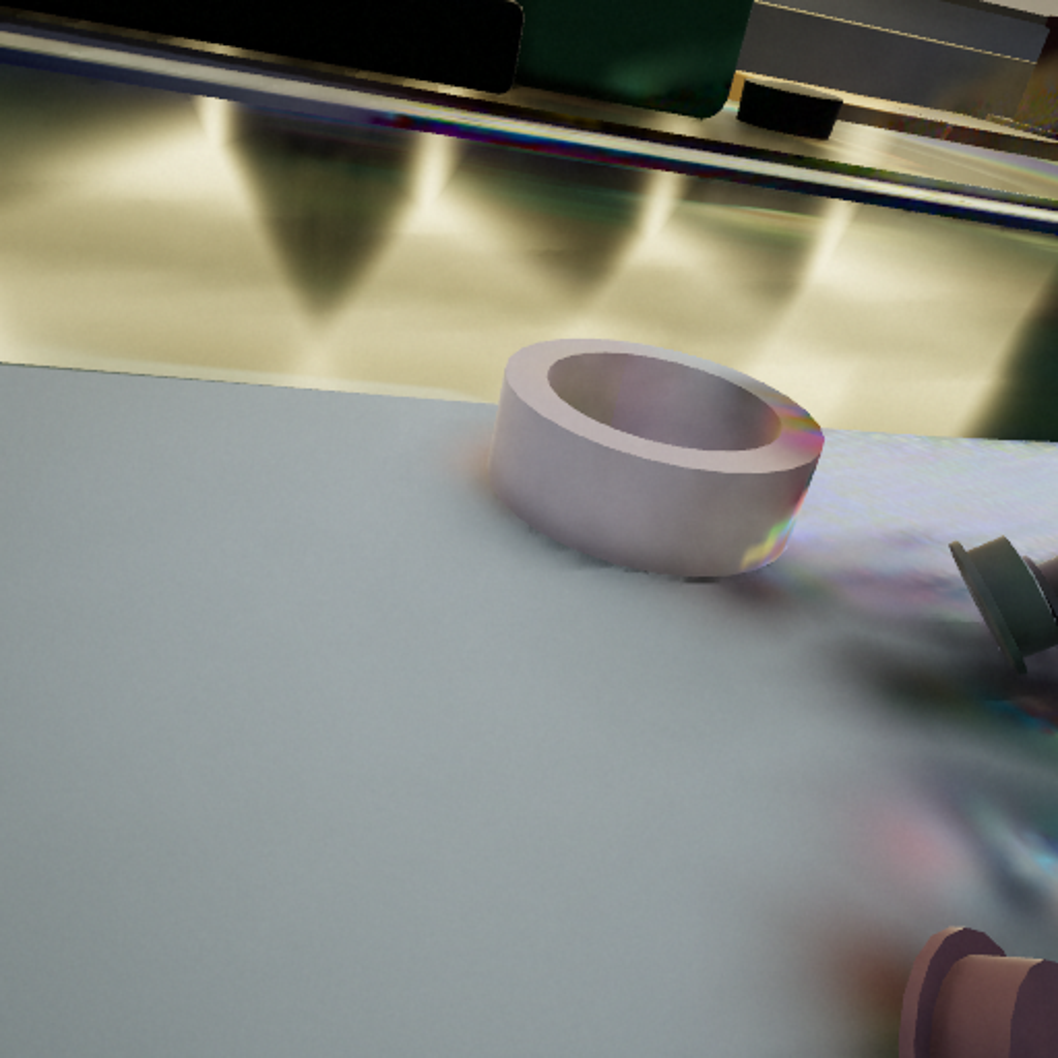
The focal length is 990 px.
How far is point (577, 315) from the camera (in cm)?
29.7
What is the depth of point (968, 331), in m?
0.374
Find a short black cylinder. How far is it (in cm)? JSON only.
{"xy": [796, 114], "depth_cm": 78.2}
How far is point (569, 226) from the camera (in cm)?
40.4
